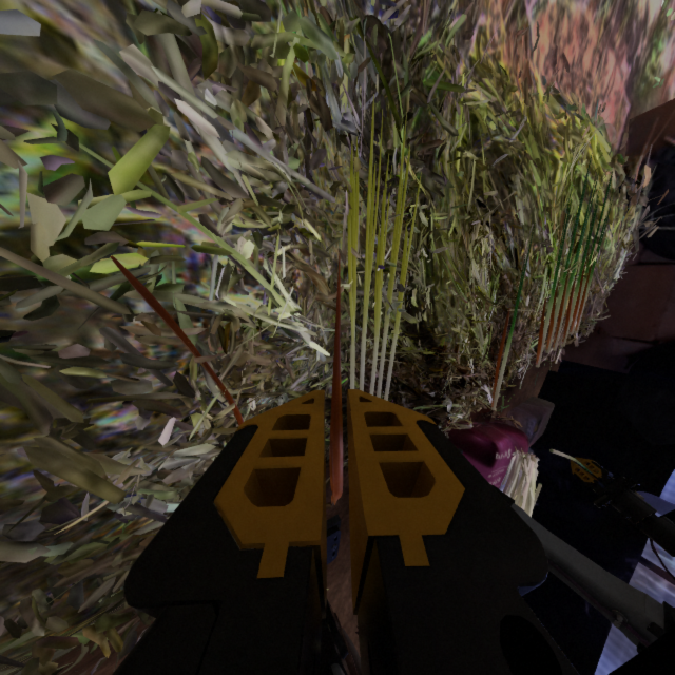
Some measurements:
Of the yellow-green stalk at column 379, row 274 and the spot at pixel column 328, row 427, the one with the larger depth is the spot at pixel column 328, row 427.
The camera sees the spot at pixel column 365, row 122 at a depth of 27 centimetres.
From where the picture was taken, the spot at pixel column 80, row 373 is about 12 centimetres away.
From the camera's viewpoint, the closer of the spot at pixel column 264, row 444 and the spot at pixel column 108, row 581 is the spot at pixel column 264, row 444.
The yellow-green stalk at column 379, row 274 and the spot at pixel column 264, row 444 are 31 centimetres apart.
From the viewpoint of this photo, the spot at pixel column 378, row 500 is 4 centimetres away.
